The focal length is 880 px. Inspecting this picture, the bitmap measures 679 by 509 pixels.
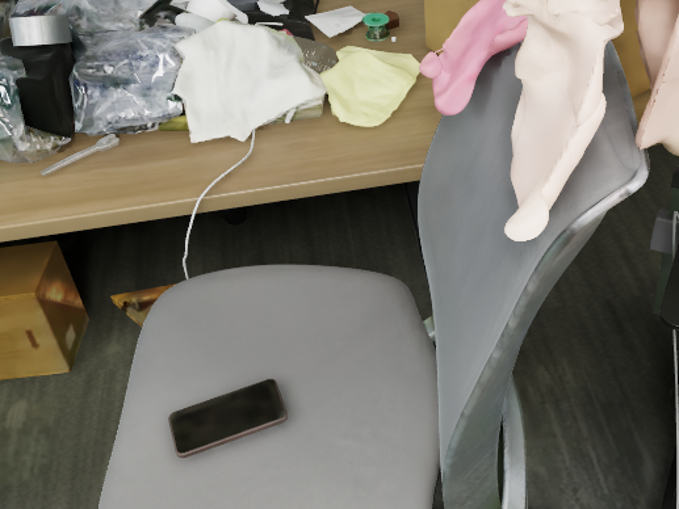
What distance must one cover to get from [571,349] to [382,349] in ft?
2.67

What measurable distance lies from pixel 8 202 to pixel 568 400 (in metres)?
1.15

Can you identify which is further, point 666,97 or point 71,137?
point 71,137

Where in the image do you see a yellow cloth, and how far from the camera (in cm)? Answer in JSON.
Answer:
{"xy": [368, 89], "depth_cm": 144.2}

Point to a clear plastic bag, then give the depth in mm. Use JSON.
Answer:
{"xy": [138, 74], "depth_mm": 1438}

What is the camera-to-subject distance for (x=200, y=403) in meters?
1.19

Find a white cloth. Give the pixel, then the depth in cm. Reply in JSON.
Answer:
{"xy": [260, 78], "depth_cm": 142.3}

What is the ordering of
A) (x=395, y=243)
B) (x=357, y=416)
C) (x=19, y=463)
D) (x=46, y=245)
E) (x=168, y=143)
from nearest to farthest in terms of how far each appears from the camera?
(x=357, y=416) < (x=168, y=143) < (x=19, y=463) < (x=46, y=245) < (x=395, y=243)

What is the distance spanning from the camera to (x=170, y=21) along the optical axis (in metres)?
1.55

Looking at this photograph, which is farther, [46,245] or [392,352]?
[46,245]

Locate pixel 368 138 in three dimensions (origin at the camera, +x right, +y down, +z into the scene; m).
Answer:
(0.044, -0.180, 1.372)

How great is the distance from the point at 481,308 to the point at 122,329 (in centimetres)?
140.5

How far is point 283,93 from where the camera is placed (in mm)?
1401

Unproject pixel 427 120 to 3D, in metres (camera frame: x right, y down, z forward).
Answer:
(0.137, -0.211, 1.392)

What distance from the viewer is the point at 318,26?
162.4cm

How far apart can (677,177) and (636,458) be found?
0.86 meters

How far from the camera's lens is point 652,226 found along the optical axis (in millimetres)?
2184

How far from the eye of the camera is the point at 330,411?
1174 millimetres

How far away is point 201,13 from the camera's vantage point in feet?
5.09

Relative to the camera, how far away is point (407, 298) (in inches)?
52.01
